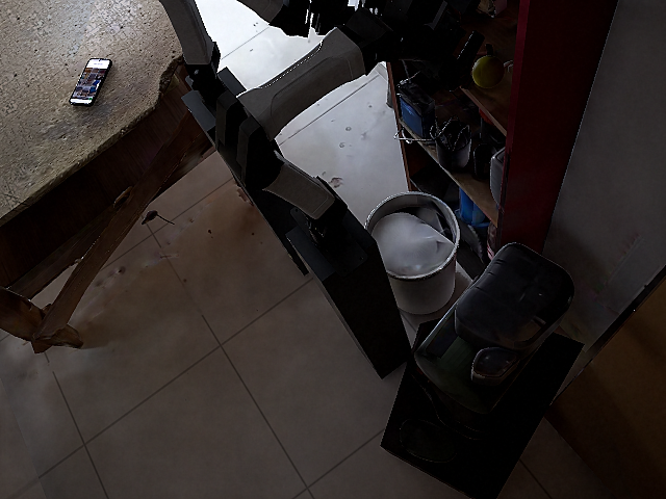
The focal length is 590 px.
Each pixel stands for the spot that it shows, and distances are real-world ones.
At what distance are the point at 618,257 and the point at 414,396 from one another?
735 mm

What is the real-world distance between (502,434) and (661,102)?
42.49 inches

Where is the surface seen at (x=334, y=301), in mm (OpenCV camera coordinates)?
(3, 117, 1310)

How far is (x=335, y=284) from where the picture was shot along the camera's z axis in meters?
1.244

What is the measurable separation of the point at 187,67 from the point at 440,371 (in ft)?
3.242

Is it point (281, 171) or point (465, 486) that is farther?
point (465, 486)

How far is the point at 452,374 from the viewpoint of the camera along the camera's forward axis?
154.9 cm

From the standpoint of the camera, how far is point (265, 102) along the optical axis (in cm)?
81.7

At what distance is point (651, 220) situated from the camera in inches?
46.50

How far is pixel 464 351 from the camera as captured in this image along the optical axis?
1.566 metres

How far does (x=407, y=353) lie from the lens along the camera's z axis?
1996mm

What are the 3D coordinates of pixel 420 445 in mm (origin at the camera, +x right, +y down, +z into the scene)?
(256, 571, 1715)

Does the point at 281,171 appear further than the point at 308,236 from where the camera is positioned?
No

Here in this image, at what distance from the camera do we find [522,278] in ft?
4.750

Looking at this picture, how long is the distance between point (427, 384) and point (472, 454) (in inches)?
9.39

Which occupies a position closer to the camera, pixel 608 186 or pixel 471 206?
pixel 608 186

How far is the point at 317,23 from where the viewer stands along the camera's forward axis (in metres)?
1.163
